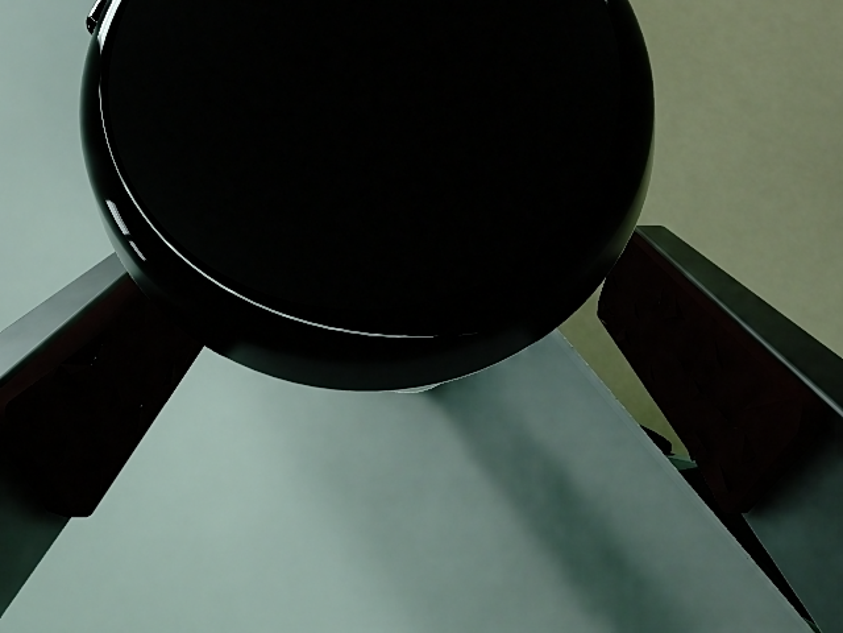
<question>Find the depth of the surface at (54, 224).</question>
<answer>14.0 centimetres</answer>
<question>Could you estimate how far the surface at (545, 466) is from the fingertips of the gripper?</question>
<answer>8.4 centimetres</answer>
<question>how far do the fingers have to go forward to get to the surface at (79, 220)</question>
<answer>7.0 centimetres</answer>
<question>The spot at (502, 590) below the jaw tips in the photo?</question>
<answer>yes</answer>
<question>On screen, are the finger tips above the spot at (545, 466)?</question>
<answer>yes</answer>
